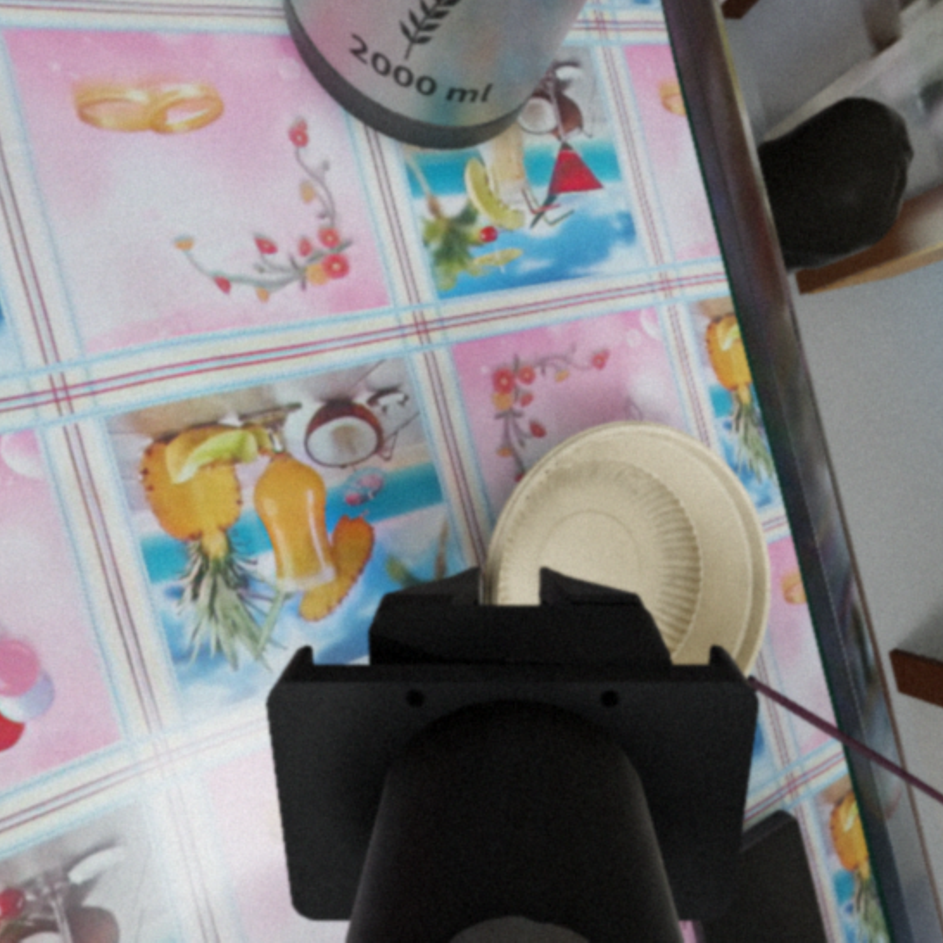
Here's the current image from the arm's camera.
Measure the sideways offset of the spot at 610,47 from the jaws. Report lengths in centimeters. No need to be exact. Format: JSON Count right as positive. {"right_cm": 6}
Would lining up on the spot at 372,196 mean heading right? Format: JSON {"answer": false}
Need the vertical delta between the gripper's pointing axis and the spot at 610,47 in end-effector coordinates. Report lengths in centimeters. No need to be exact. Format: JSON Use signs: + is down. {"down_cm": -25}
Along the direction of approach, how far does the spot at 610,47 lie ahead of the tips? Report lengths in centimeters. No need to be exact. Format: JSON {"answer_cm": 16}
If the end effector travels 4 cm straight along where it's pointed, does it stop short of the spot at 372,196? Format: JSON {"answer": true}
